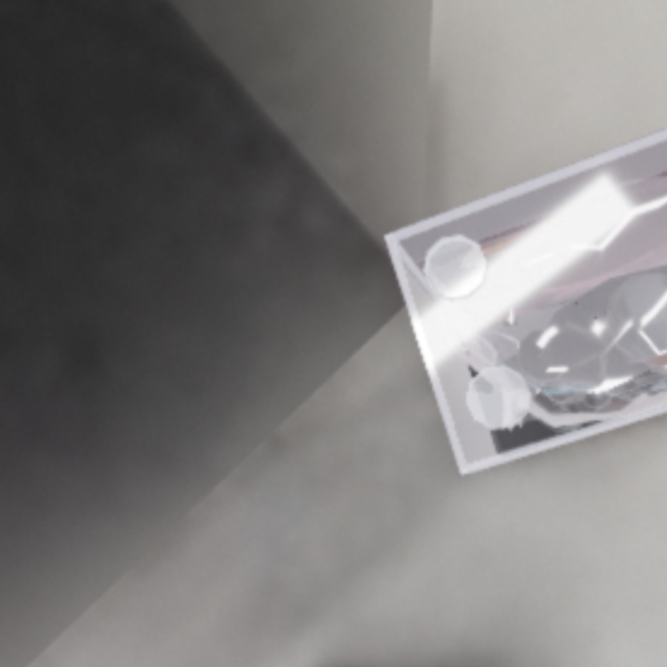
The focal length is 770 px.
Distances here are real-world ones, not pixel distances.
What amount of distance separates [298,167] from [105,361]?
0.133 ft

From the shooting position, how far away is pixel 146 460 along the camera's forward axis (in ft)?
0.540

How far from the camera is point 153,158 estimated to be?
0.091m

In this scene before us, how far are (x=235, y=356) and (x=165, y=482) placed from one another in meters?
0.049

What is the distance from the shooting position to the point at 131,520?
19.1 centimetres

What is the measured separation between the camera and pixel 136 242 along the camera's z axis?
10.1 cm

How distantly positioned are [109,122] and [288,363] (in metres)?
0.104

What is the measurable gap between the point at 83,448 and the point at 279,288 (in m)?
0.045

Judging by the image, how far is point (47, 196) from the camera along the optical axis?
0.275 ft

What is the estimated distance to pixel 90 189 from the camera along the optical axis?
0.088m

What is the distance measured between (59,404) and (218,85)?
0.185 ft

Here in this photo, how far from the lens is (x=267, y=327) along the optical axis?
0.507ft

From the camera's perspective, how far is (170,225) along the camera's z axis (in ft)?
0.340

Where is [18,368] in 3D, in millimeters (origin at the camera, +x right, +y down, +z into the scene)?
(-41, 5, 104)

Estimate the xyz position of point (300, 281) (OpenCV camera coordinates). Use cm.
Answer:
(-0.6, -0.9, 14.9)

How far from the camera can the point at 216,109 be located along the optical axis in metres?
0.092

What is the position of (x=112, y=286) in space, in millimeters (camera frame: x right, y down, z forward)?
(-29, -6, 105)
